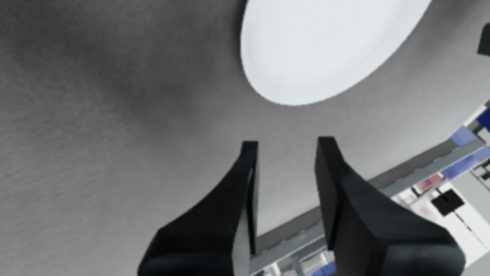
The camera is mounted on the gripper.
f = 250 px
Q1. In 3D, how far are the fingertips from the spot at (161, 193) in cm? Round it.
A1. approx. 25 cm

Q2. What's the offset between my fingertips and the spot at (486, 39), per axis of my own frame in cm? Round it.
A2. 16 cm right, then 5 cm up, then 8 cm forward

